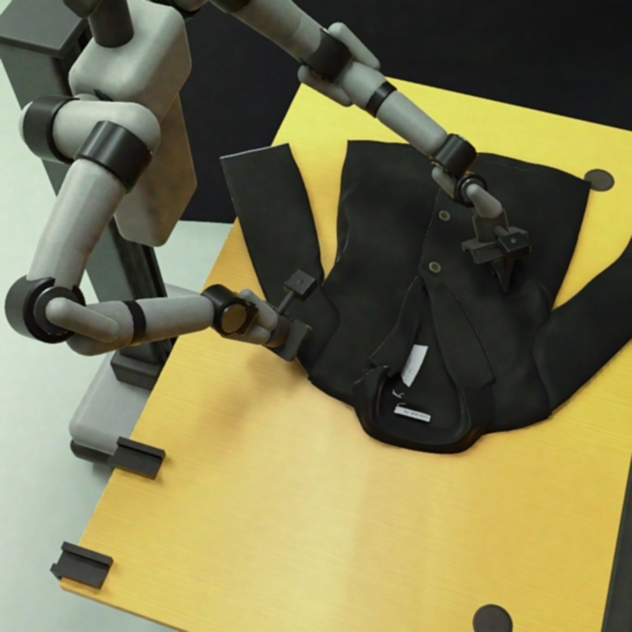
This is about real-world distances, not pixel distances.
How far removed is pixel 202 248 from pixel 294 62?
64.4cm

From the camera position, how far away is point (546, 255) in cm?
170.9

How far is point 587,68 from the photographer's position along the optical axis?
88.02 inches

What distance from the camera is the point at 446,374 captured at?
159.8 centimetres

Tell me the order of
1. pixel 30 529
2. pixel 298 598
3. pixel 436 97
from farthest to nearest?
1. pixel 30 529
2. pixel 436 97
3. pixel 298 598

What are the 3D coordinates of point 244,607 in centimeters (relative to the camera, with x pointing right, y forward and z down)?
(-10.6, 139.3, 43.6)

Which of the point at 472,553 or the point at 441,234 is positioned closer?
the point at 472,553

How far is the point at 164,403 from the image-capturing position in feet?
5.19

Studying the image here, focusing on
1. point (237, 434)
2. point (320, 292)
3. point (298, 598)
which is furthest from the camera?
point (320, 292)

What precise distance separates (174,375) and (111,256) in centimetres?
33.1

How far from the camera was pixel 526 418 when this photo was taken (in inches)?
60.39

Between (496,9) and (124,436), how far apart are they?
4.262 ft

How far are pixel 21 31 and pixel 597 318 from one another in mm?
1048

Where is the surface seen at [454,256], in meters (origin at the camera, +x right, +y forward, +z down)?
(0.253, 1.700, -0.109)

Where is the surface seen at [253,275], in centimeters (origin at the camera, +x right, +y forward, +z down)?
(-11.5, 172.2, -7.5)

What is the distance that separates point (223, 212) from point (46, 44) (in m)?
1.34

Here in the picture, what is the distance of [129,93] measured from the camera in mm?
1327

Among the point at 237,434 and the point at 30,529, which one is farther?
the point at 30,529

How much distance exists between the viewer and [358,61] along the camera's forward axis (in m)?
1.59

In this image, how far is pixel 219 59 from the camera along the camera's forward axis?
2296mm

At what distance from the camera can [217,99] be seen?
2.39m

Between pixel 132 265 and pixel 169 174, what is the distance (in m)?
0.30

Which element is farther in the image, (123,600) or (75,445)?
(75,445)
